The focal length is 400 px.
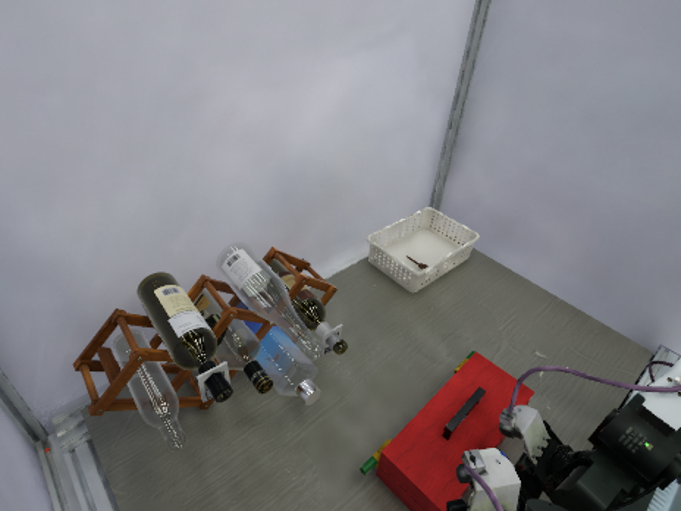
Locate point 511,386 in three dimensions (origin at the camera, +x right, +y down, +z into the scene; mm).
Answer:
(341, 262, 808)

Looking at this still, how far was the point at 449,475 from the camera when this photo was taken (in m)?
0.671

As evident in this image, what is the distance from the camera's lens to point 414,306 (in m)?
1.090

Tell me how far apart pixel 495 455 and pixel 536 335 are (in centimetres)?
63.6

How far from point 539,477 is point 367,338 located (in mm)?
469

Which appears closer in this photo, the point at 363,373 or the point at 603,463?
the point at 603,463

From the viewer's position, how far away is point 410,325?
3.400 ft

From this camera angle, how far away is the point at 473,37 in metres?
1.068

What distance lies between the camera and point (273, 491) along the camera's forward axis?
0.719 metres

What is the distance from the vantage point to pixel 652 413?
1.635ft

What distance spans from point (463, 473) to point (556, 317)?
2.518 ft

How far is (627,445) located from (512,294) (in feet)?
2.215

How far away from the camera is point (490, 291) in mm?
1152

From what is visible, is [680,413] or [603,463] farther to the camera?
[603,463]

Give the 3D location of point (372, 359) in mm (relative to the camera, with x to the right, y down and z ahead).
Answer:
(74, 242, 948)

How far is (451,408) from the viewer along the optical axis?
76.4 cm

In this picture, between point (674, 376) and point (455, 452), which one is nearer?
point (674, 376)

